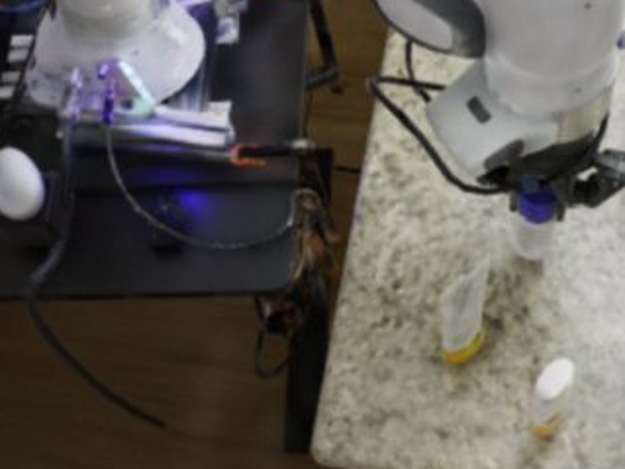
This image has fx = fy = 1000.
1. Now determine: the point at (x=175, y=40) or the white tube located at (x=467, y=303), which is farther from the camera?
The point at (x=175, y=40), it's more distant.
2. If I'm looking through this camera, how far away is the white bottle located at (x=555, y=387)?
798mm, roughly.
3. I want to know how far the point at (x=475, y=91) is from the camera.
699mm or so.
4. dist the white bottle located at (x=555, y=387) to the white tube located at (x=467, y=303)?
About 106mm apart.
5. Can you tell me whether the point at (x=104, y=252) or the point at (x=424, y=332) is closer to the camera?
That would be the point at (x=424, y=332).
